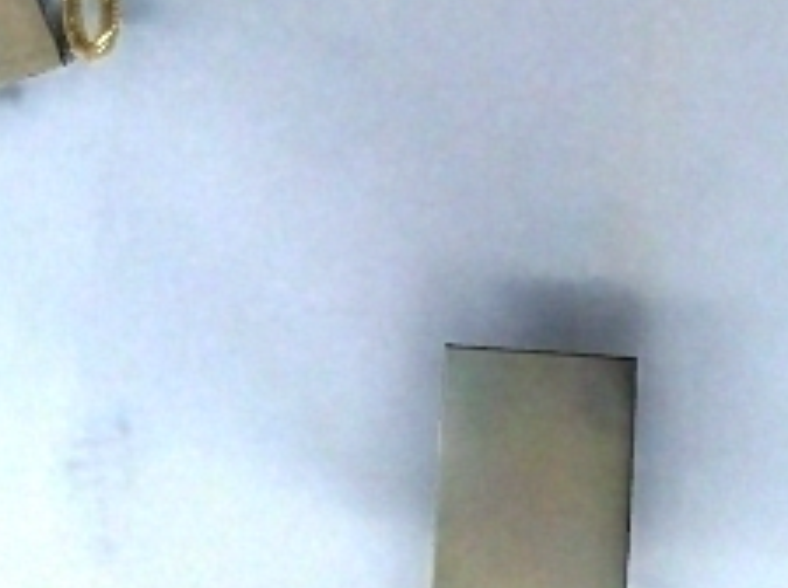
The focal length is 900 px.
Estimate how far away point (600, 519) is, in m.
0.156
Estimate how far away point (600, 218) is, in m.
0.172
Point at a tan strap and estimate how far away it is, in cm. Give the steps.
Position in the image: (562, 418)
Opposite edges: (431, 571), (626, 580)
Size in pixels = √((626 − 431)² + (580 − 571)²) = 195 px
True size ≈ 3.4 cm
Distance = focal length × true size / size in pixels = 900 × 3.4 / 195 = 15.7 cm
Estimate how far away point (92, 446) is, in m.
0.185
